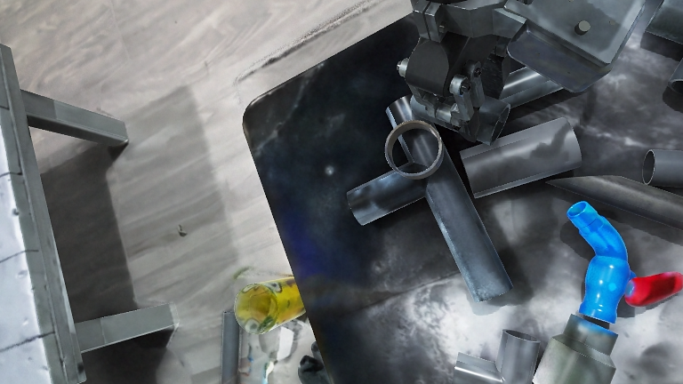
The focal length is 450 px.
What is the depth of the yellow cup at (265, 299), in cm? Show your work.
True span: about 6.2 cm
Endpoints: (259, 282), (275, 327)
Span in the image = sqrt((275 - 259)^2 + (327 - 282)^2) = 48 px
Distance from the camera = focal length * true span / span in the image = 450 * 6.2 / 48 = 58.1 cm
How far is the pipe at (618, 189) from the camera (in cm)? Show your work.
True span: about 2.3 cm
Endpoints: (613, 207), (623, 176)
Span in the image = sqrt((623 - 613)^2 + (207 - 176)^2) = 33 px
Distance from the camera = focal length * true span / span in the image = 450 * 2.3 / 33 = 31.4 cm
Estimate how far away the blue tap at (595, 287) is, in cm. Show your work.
True span: about 5.7 cm
Endpoints: (578, 311), (626, 248)
Span in the image = sqrt((626 - 578)^2 + (311 - 248)^2) = 79 px
Distance from the camera = focal length * true span / span in the image = 450 * 5.7 / 79 = 32.5 cm
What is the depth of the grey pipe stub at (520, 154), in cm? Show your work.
True span: about 3.9 cm
Endpoints: (513, 133), (530, 182)
Span in the image = sqrt((530 - 513)^2 + (182 - 133)^2) = 52 px
Distance from the camera = focal length * true span / span in the image = 450 * 3.9 / 52 = 33.8 cm
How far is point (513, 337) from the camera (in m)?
0.334
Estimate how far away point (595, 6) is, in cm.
19.2
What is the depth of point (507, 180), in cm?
33.9
